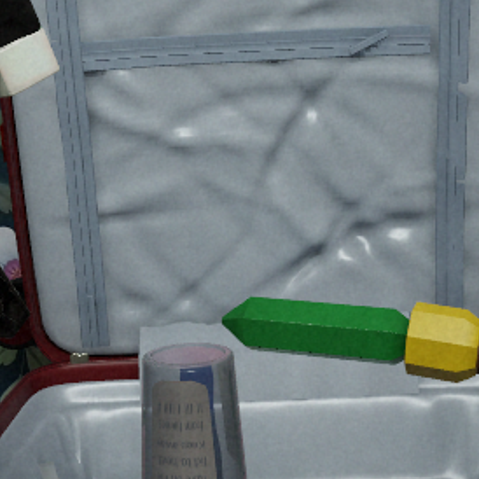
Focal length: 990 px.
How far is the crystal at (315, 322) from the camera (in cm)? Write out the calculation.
Physical size: about 2.9 cm
Opposite edges: (312, 356), (317, 302)
Apparent size = sqrt((317 - 312)^2 + (356 - 302)^2) = 54 px
Depth = focal length * physical size / apparent size = 990 * 2.9 / 54 = 53.2 cm
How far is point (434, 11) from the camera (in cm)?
77.4
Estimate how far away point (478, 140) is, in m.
0.804
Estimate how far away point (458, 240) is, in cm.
83.2
